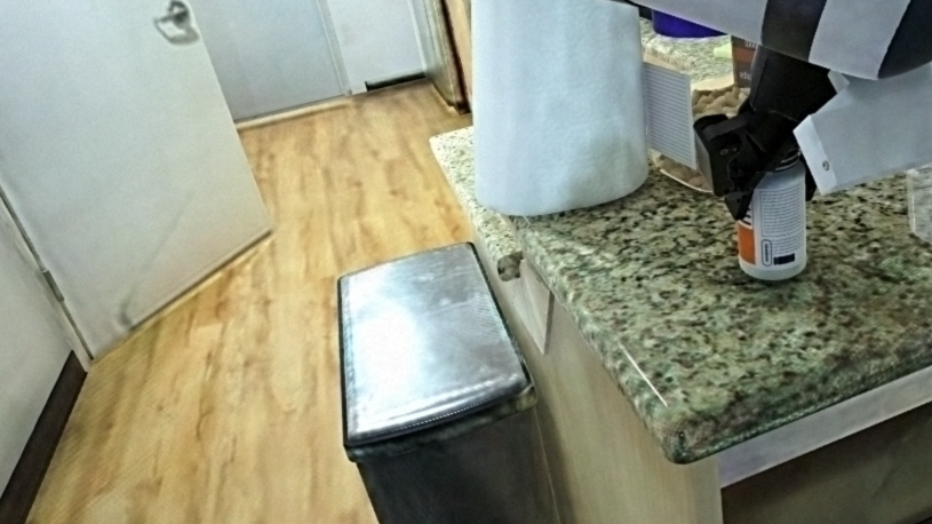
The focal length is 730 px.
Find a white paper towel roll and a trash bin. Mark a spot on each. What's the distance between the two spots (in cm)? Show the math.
White paper towel roll: pixel (573, 60), depth ≈ 64.2 cm
Trash bin: pixel (440, 413), depth ≈ 94.3 cm
Offset in the image plane ≈ 43.2 cm
Depth offset = 94.3 - 64.2 = 30.1 cm
Distance = √(offset in the image plane² + depth offset²) = √(43.2² + 30.1²) = 52.7 cm
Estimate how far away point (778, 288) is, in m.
0.543
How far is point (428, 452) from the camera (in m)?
0.953
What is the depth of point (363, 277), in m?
1.296
